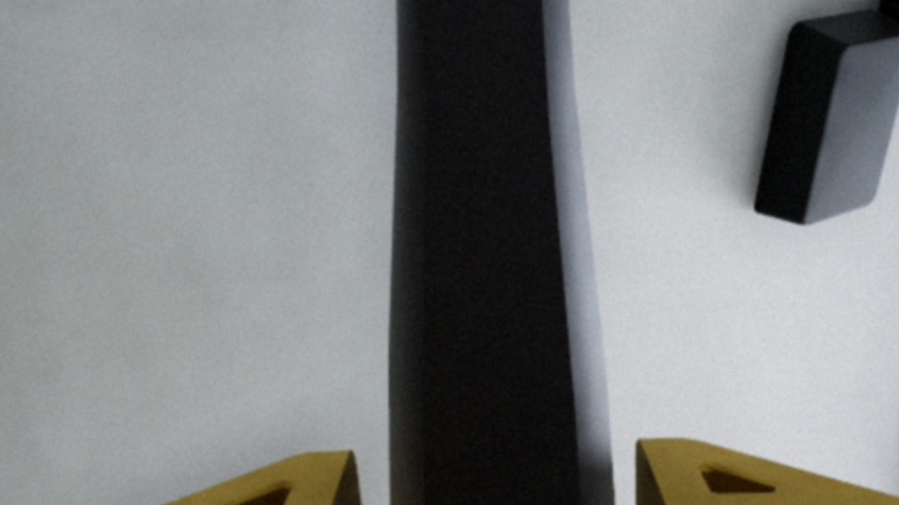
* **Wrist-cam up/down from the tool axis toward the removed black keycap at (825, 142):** up
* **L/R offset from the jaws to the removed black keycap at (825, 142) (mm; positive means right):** +43
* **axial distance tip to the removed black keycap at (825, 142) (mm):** 47
